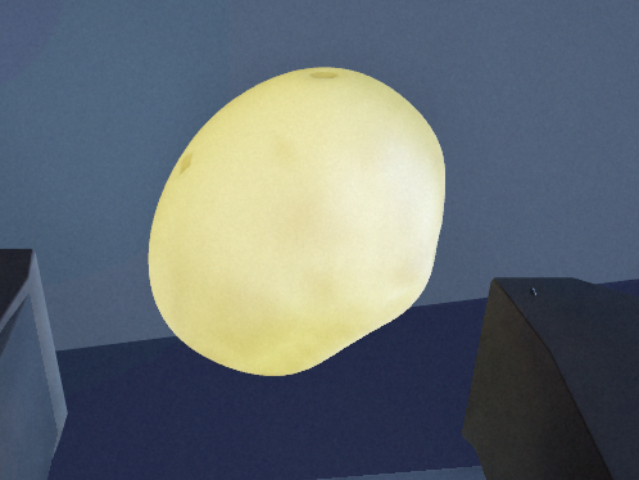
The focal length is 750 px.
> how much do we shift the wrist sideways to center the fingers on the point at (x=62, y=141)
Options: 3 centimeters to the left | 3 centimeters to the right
3 centimeters to the left
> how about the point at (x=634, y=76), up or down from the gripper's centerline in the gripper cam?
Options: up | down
up
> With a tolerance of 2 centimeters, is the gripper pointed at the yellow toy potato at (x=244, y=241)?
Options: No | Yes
Yes
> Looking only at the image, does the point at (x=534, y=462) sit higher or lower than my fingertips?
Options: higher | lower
lower
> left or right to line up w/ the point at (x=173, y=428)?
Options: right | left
left
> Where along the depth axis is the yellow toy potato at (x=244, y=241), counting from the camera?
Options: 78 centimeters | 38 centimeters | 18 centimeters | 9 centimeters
9 centimeters
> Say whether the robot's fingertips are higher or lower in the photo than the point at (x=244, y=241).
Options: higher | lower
lower
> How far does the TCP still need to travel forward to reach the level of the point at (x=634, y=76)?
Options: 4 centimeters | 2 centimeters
4 centimeters
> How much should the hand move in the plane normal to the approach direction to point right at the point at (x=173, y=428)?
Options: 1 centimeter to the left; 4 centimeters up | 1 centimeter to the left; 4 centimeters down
1 centimeter to the left; 4 centimeters down
